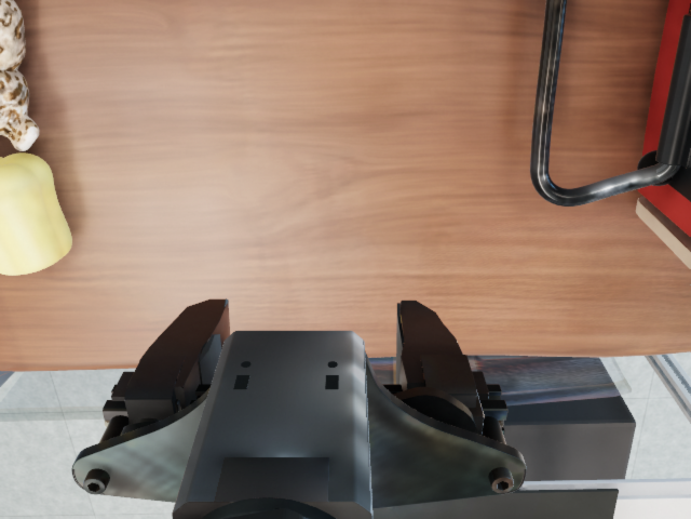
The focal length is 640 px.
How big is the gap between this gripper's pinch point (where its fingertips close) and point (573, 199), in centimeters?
14.6

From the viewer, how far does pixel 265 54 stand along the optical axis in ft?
0.98

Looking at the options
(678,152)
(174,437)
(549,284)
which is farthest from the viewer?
(549,284)

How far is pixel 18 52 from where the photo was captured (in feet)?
0.93

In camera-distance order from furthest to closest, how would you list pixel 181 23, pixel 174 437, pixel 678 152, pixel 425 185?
pixel 425 185
pixel 181 23
pixel 678 152
pixel 174 437

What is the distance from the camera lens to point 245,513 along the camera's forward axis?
8.8 centimetres

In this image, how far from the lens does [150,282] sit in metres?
0.35

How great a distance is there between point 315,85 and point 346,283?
0.11m

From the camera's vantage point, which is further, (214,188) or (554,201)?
(214,188)

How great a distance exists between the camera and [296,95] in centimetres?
30.6

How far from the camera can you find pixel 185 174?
0.33 meters

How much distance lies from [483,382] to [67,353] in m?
0.29

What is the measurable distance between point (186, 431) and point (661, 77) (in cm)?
26.3

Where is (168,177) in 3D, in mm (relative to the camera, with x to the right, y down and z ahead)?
(-90, -42, 326)

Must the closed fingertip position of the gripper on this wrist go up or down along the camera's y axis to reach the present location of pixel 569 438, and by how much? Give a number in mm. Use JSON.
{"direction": "down", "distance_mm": 181}

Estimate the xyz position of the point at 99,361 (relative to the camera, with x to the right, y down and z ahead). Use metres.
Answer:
(-0.146, 0.061, 0.379)

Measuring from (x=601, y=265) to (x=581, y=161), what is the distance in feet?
0.20

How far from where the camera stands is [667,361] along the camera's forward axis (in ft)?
2.45

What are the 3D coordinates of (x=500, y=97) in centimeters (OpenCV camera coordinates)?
(7.4, -7.7, 30.4)

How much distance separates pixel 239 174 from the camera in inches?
12.77

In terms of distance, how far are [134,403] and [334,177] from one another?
195 mm

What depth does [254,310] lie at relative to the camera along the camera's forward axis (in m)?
0.36

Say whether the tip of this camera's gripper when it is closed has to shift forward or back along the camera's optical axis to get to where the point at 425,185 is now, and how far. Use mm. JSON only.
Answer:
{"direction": "forward", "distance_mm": 124}

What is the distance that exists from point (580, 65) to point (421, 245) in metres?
0.12

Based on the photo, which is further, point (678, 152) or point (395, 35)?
point (395, 35)

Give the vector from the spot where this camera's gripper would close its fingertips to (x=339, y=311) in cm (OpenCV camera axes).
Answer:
(0.7, 0.9, 15.9)

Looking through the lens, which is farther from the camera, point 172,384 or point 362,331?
point 362,331
